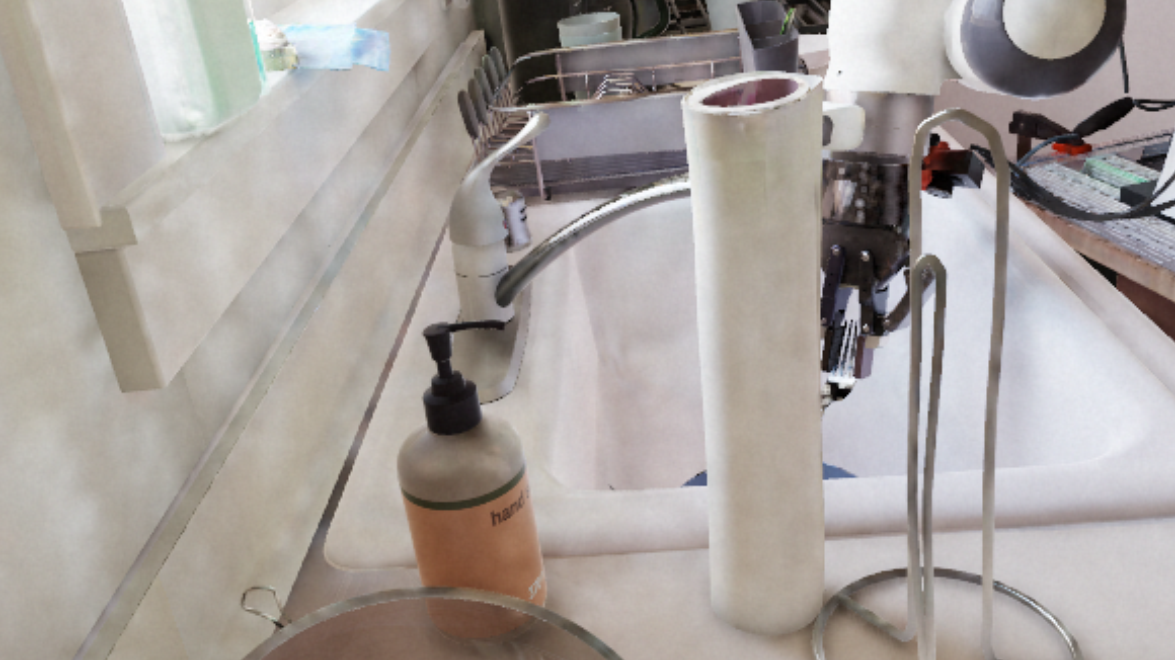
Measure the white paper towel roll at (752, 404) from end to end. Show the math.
Real size ~ 28.3 cm
Edges: (752, 73), (752, 633)
Size in the image = 633 - 73 = 560 px
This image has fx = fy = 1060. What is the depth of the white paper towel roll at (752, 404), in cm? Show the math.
Distance from the camera = focal length * real size / size in the image = 1060 * 28.3 / 560 = 53.6 cm
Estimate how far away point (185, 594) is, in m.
0.542
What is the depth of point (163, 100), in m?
0.588
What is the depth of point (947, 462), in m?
0.970
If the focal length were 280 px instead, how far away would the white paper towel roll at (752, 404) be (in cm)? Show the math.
Distance from the camera = focal length * real size / size in the image = 280 * 28.3 / 560 = 14.2 cm
